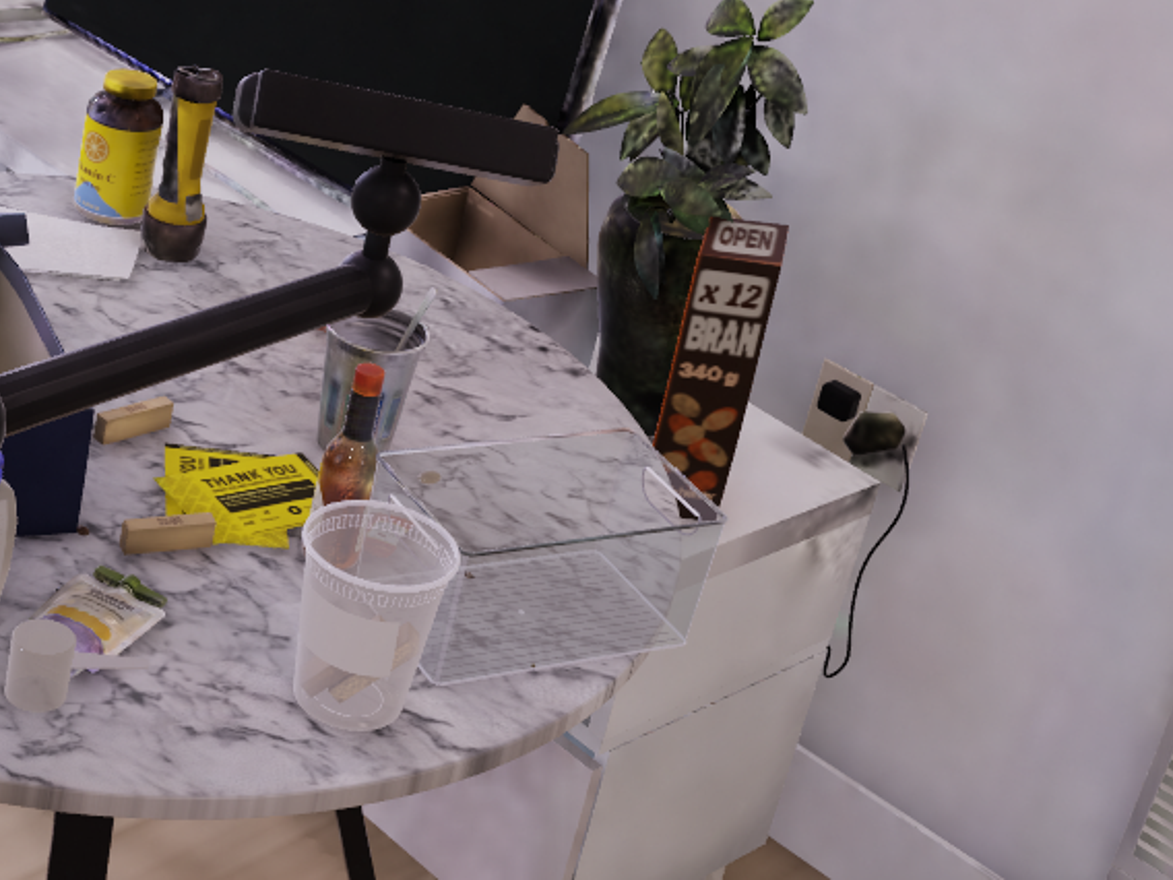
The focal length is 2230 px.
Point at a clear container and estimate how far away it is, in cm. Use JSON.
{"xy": [597, 577], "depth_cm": 175.3}
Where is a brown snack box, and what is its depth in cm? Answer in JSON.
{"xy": [717, 414], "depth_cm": 227.4}
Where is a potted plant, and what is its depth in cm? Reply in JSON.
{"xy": [653, 242], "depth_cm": 230.3}
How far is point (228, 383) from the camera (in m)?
2.10
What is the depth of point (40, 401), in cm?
101.3
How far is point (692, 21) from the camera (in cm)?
274.6
